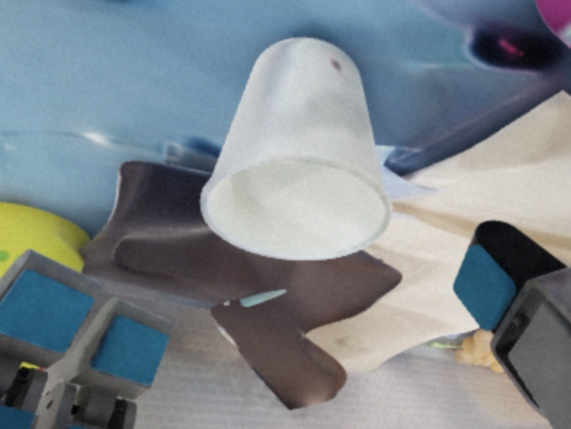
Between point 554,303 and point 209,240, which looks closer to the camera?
point 554,303

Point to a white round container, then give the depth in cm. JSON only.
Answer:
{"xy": [300, 186], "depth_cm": 19.1}

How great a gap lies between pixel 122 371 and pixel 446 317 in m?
0.32

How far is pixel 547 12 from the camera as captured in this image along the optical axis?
0.401ft

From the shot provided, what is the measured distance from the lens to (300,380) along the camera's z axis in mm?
411

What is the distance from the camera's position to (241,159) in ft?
0.41

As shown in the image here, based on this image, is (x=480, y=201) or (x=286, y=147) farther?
(x=480, y=201)

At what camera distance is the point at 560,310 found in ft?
0.27

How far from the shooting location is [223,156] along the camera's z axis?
13.8 centimetres

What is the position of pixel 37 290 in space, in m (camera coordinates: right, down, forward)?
(-0.074, 0.023, 0.127)

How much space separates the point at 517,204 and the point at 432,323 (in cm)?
18.4

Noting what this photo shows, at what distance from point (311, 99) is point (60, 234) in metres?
0.25

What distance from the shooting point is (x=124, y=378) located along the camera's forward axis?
14.4 cm

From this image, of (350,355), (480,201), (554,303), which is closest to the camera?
(554,303)

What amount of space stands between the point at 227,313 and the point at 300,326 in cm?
9.6

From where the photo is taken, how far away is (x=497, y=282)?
0.10 meters

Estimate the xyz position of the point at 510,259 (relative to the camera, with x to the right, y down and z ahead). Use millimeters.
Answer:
(63, 13, 99)

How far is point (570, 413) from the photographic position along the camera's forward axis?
0.272ft
